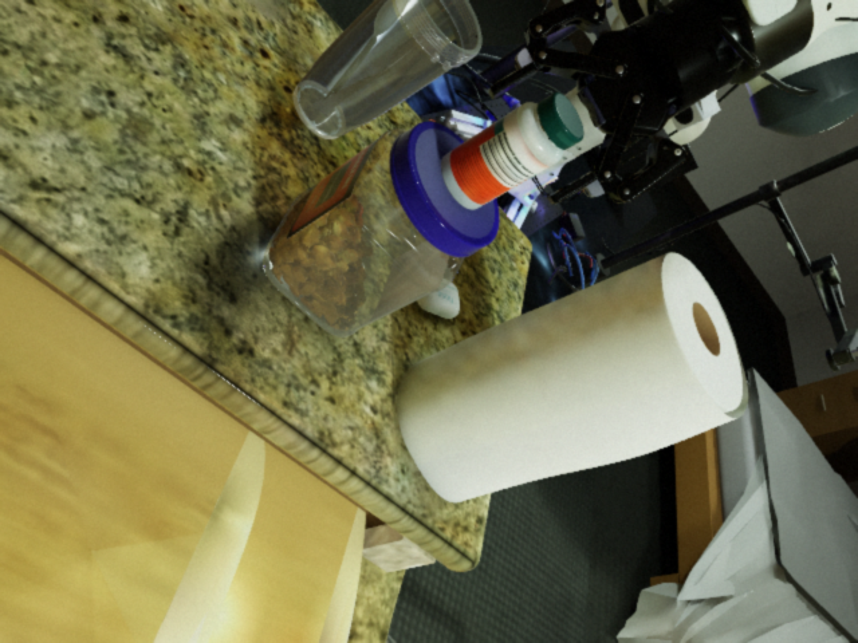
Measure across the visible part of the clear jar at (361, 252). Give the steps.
Real size ≈ 13.5 cm
Opposite edges: (324, 178), (391, 313)
Size in pixels = √((391 − 324)² + (313 − 178)²) = 151 px
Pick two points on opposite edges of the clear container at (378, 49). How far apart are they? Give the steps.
Real size ≈ 8.5 cm
Opposite edges: (358, 17), (407, 97)
Size in pixels = √((407 − 358)² + (97 − 17)²) = 94 px
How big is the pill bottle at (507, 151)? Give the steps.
Real size ≈ 8.8 cm
Opposite edges: (446, 187), (544, 131)
Size in pixels = √((544 − 446)² + (187 − 131)²) = 113 px
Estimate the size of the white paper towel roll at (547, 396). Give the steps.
Real size ≈ 30.4 cm
Opposite edges: (409, 452), (729, 325)
Size in pixels = √((729 − 409)² + (452 − 325)²) = 344 px
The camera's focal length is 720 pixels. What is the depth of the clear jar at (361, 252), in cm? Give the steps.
Distance = focal length × real size ÷ size in pixels = 720 × 13.5 ÷ 151 = 64.4 cm
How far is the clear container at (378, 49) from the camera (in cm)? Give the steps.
Distance = focal length × real size ÷ size in pixels = 720 × 8.5 ÷ 94 = 65.1 cm
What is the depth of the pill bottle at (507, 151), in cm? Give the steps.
Distance = focal length × real size ÷ size in pixels = 720 × 8.8 ÷ 113 = 56.1 cm
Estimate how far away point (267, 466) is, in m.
0.667
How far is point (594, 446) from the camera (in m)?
0.593
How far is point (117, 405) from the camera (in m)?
0.581
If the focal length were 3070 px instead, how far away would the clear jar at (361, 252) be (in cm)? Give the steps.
Distance = focal length × real size ÷ size in pixels = 3070 × 13.5 ÷ 151 = 274.5 cm
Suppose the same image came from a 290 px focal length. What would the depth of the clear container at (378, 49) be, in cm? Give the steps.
Distance = focal length × real size ÷ size in pixels = 290 × 8.5 ÷ 94 = 26.2 cm
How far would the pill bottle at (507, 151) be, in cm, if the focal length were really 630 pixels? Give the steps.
Distance = focal length × real size ÷ size in pixels = 630 × 8.8 ÷ 113 = 49.1 cm
